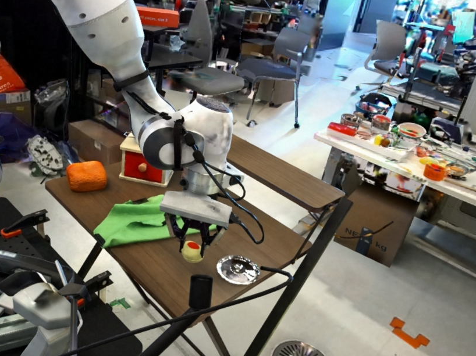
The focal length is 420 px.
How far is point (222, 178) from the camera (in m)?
0.839
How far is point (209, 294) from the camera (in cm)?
47.1
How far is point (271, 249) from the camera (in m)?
1.065
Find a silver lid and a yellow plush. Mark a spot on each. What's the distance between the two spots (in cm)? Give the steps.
Silver lid: at (232, 265), depth ≈ 98.7 cm
Yellow plush: at (194, 250), depth ≈ 92.9 cm
Difference in the image plane ≈ 9.9 cm
Depth difference = 98.7 - 92.9 = 5.8 cm
Total distance = √(difference in the image plane² + depth difference²) = √(9.9² + 5.8²) = 11.5 cm
